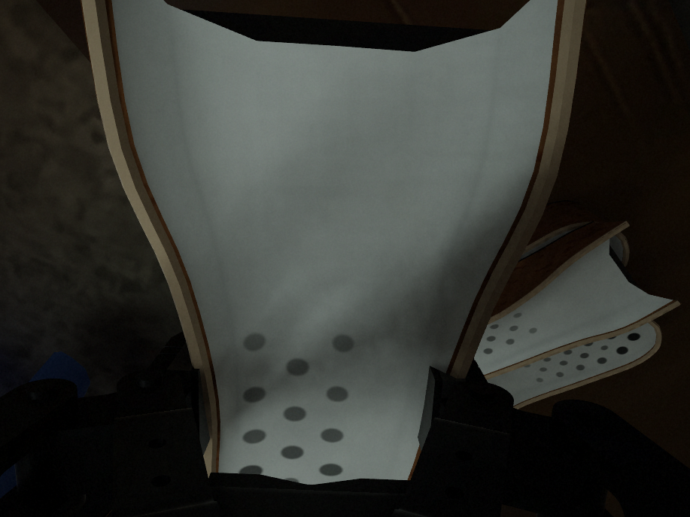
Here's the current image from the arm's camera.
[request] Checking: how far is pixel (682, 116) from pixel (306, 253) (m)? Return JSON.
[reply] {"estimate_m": 0.342}
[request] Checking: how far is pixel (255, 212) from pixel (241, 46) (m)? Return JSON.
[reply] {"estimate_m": 0.031}
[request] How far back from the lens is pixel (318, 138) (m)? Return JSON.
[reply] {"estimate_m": 0.110}
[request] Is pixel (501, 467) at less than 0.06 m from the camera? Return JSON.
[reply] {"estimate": false}
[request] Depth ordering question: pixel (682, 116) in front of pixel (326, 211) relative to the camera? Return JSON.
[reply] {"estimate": false}
